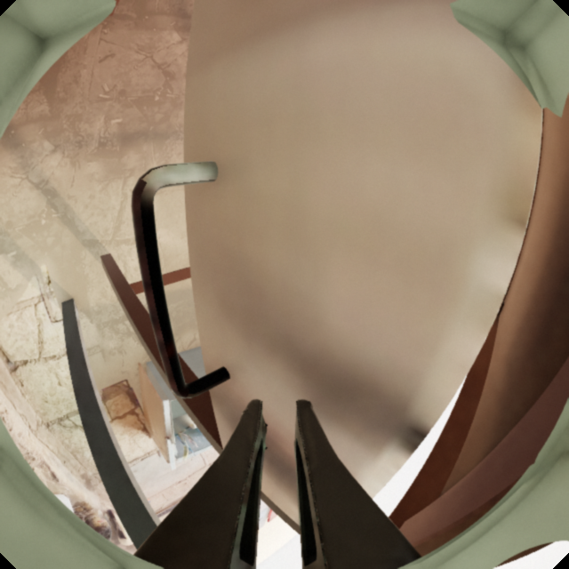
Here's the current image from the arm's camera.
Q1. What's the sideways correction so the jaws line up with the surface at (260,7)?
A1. Left 0.2 in.

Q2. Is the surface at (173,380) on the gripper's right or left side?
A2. Left.

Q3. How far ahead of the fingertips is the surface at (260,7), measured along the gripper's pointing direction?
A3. 1.0 in.

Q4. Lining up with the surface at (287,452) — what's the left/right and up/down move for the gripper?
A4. Right 0.1 in; down 1.9 in.

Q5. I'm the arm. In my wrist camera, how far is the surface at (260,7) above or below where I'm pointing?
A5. Up 5.6 in.

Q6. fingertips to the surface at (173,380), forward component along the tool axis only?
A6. 0.8 in.

